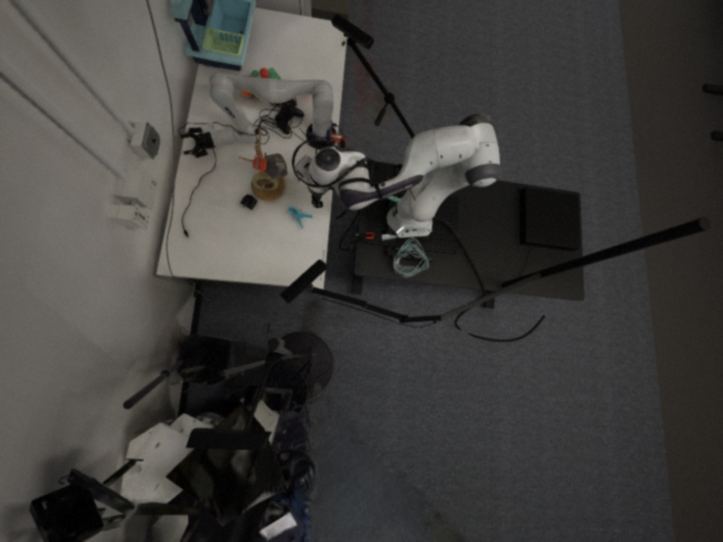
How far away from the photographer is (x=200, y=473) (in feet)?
4.179

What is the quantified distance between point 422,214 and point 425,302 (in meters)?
1.270

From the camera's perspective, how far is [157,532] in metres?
1.669

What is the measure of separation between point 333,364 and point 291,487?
74.4 centimetres

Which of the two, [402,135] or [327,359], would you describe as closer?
[327,359]

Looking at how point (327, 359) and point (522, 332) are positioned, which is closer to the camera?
point (327, 359)

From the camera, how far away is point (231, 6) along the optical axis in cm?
184.0

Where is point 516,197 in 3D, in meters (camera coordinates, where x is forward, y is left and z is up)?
(1.833, -0.824, 0.393)

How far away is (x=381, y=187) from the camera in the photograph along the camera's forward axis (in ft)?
3.334

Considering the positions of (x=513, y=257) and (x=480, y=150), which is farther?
(x=513, y=257)

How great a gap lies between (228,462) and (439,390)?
4.849 ft

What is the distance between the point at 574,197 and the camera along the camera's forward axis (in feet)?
5.951

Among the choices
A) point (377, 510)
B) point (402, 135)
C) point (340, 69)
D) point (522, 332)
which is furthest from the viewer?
point (402, 135)

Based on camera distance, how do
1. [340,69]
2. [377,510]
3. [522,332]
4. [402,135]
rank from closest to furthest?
[340,69], [377,510], [522,332], [402,135]

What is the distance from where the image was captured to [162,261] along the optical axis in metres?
1.584

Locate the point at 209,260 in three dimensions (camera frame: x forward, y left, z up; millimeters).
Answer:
(1612, 712, 51)

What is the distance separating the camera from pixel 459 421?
2324mm

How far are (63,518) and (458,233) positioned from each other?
1780 millimetres

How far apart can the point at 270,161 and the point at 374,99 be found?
1.635 m

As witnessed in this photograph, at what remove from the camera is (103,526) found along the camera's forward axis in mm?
1046

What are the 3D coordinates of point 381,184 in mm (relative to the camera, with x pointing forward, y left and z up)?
(1016, -60, 254)

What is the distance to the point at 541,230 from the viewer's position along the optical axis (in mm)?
1750

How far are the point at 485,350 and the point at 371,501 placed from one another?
4.045 ft
